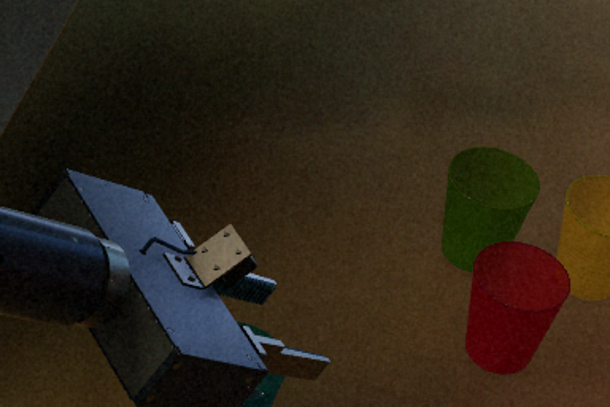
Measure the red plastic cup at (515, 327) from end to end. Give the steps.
True size ≈ 10.0 cm
Edge pixels: (510, 373), (525, 243)
Size in the image = √((525 − 510)² + (373 − 243)²) = 131 px
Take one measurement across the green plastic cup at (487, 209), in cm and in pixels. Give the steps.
True size ≈ 6.6 cm
Edge pixels: (444, 205), (527, 214)
Size in the image = √((527 − 444)² + (214 − 205)²) = 83 px
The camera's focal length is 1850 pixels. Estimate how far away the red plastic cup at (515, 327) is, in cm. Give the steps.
Depth = focal length × true size ÷ size in the image = 1850 × 10.0 ÷ 131 = 141.2 cm
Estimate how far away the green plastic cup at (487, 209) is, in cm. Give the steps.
Depth = focal length × true size ÷ size in the image = 1850 × 6.6 ÷ 83 = 147.1 cm
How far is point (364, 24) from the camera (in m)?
1.729
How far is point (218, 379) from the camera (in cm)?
104.1
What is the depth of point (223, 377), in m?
1.043
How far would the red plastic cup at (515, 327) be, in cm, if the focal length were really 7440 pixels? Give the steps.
Depth = focal length × true size ÷ size in the image = 7440 × 10.0 ÷ 131 = 567.9 cm
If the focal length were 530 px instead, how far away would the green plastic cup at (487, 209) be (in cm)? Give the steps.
Depth = focal length × true size ÷ size in the image = 530 × 6.6 ÷ 83 = 42.1 cm
